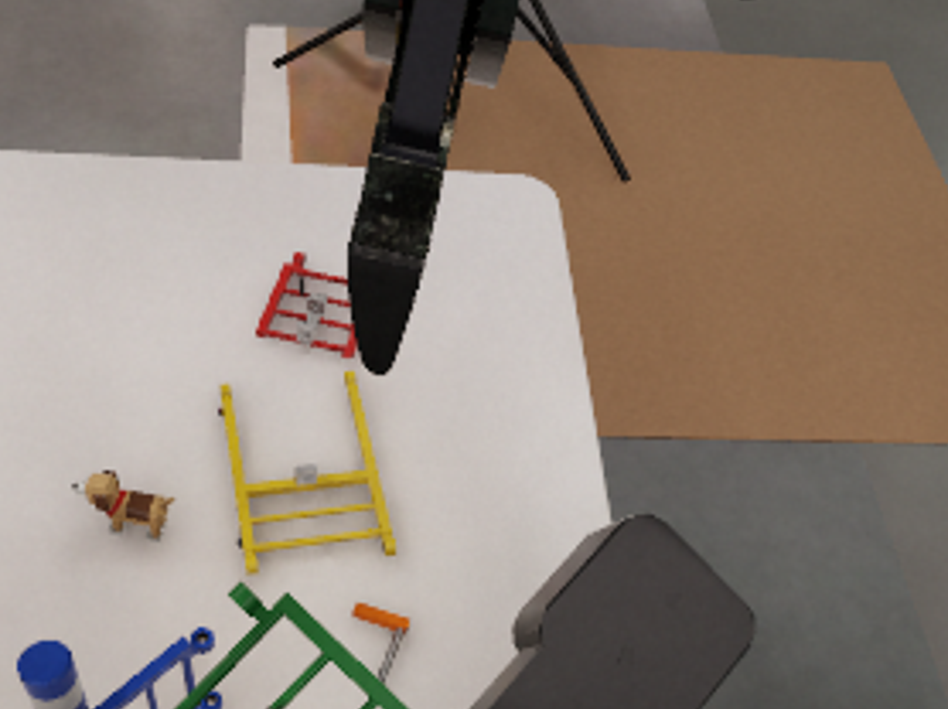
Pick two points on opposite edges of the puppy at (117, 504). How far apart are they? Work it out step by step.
Real span ≈ 7.1 cm
Endpoints: (73, 484), (166, 528)
Span in pixels = √((166 - 73)² + (528 - 484)²) = 103 px
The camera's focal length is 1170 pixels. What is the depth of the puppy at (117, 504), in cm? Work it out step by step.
Distance from the camera = focal length · real span / span in pixels = 1170 · 7.1 / 103 = 80.7 cm
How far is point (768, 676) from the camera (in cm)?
173.8
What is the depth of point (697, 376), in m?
2.10
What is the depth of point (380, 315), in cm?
42.5
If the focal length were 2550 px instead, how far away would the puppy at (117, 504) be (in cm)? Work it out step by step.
Distance from the camera = focal length · real span / span in pixels = 2550 · 7.1 / 103 = 175.8 cm
